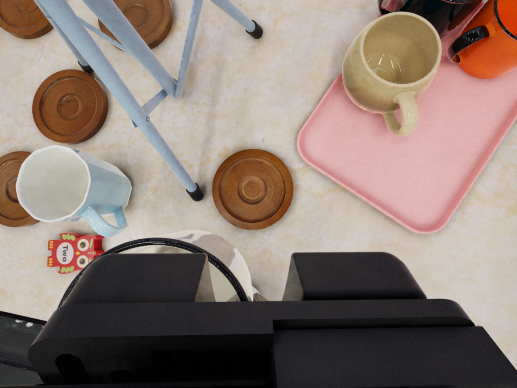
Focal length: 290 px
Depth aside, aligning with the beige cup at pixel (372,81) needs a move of 13.8 cm to the right and 7.5 cm up.
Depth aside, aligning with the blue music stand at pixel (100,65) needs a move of 10.4 cm to the left and 10.3 cm up.
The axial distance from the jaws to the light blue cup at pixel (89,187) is 16.8 cm.
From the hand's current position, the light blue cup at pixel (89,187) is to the left.
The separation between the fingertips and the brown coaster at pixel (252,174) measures 25.7 cm.
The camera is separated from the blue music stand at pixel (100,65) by 21.3 cm.
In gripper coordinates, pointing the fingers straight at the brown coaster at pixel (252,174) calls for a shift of 0.7 cm to the right and 5.0 cm down.
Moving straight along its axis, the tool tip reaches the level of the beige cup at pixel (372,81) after 22.4 cm.
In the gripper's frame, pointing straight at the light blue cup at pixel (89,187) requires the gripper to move down.
